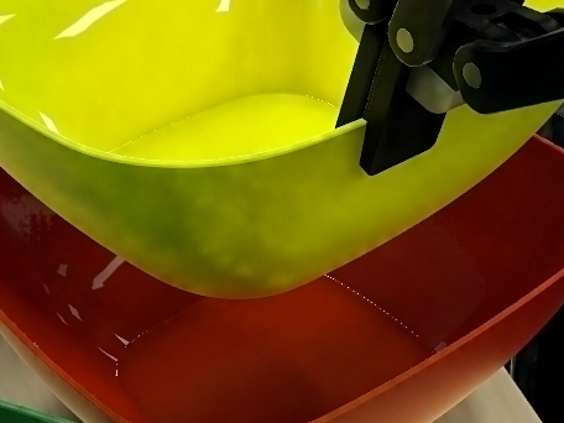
### What's the camera's distance to the spot at pixel x=402, y=167? Measure in millimetres. Digits only.
273

### What's the camera's distance to the spot at pixel x=240, y=220? Measure in millimetres. Digits only.
255

### What's the camera's distance to the spot at pixel x=230, y=271? Measure in millimetres. Digits only.
279

### What's the camera's distance to the spot at pixel x=241, y=64? Measure in millimetres. Digits only.
431

### What's the camera's distance to the spot at pixel x=432, y=92? Measure in millimetres. Digits only.
233

### What's the camera's distance to the spot at pixel x=435, y=403? Measure in millimetres. Digits only.
331

### camera to the spot at pixel x=123, y=87 distance pls
Measure in millimetres. Digits only.
409

### Using depth, how far is the spot at pixel x=240, y=220 from the spot at pixel x=432, y=92? Measure in millimetres. Digits only.
54

